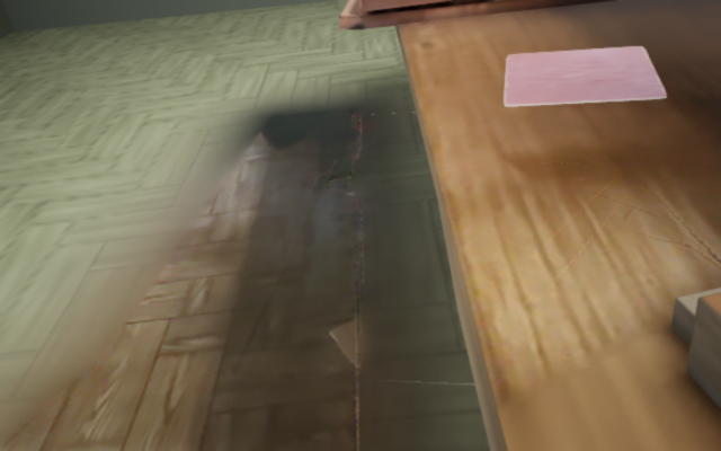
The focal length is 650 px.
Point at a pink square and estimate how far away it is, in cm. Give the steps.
Position in the image: (614, 80)
Edge pixels: (504, 79), (656, 72)
Span in the image = sqrt((656 - 504)^2 + (79 - 72)^2) = 152 px
Physical span: about 9.2 cm
Depth = focal length * physical span / span in the image = 650 * 9.2 / 152 = 39.3 cm
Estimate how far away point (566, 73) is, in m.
0.42
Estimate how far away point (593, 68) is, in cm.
42.3
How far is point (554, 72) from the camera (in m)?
0.42
